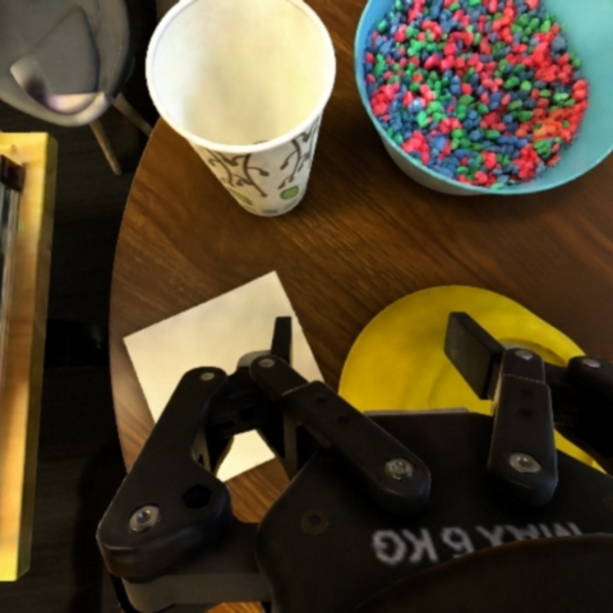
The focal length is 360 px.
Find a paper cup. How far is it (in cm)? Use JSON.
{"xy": [249, 59], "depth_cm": 20.8}
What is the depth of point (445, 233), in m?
0.27
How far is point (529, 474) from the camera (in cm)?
7.0
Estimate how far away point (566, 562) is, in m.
0.04
